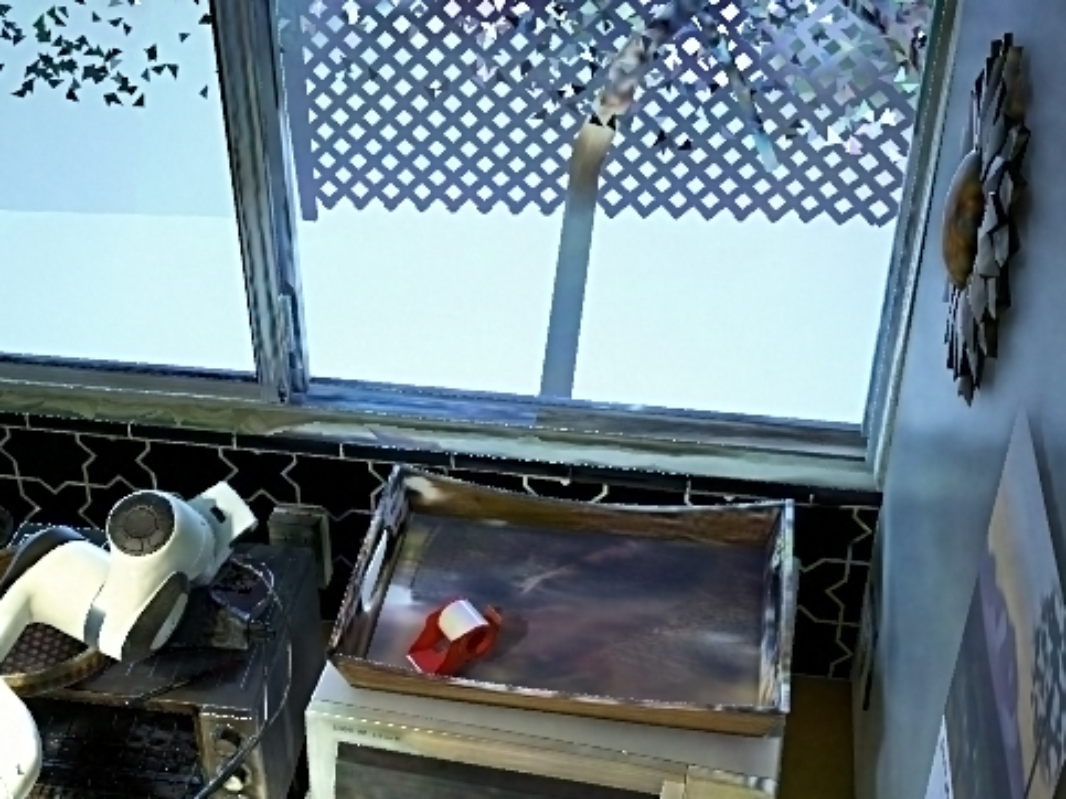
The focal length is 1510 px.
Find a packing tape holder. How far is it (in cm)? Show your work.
Pixel: (464, 621)
Edge pixels: (413, 664), (493, 609)
Apparent span = sqrt((493 - 413)^2 + (664 - 609)^2) = 97 px
Real span ≈ 11.2 cm
Depth = focal length * real span / apparent span = 1510 * 11.2 / 97 = 174.4 cm
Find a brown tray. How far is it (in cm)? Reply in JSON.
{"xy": [638, 627], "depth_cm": 176.9}
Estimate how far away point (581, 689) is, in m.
1.693
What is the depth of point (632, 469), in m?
1.990
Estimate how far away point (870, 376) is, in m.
1.976
